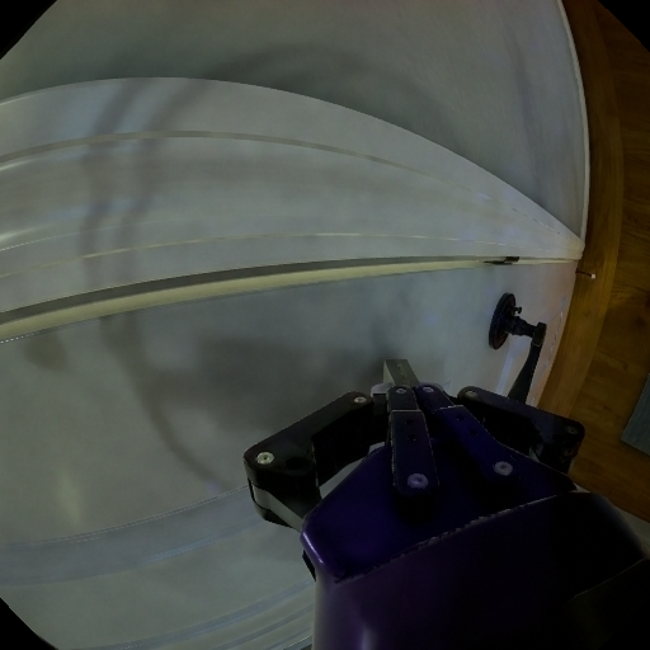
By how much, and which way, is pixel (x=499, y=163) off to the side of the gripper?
Close to 0.109 m right.
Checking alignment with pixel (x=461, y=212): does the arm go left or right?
I'm going with right.
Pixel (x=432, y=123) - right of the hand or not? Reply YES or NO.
YES
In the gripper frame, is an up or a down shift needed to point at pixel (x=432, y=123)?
Shift up.
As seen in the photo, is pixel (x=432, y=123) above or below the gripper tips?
Pixel (x=432, y=123) appears above the gripper tips in the photo.
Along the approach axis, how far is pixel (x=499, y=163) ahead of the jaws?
Pixel (x=499, y=163): 0.080 m.
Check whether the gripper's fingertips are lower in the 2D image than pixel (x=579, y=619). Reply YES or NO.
NO.
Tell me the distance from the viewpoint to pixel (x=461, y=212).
Depth: 0.163 m.
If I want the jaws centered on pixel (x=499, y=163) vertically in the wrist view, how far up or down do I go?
A correction of 0.156 m up.
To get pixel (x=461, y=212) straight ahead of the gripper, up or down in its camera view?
Looks like up.
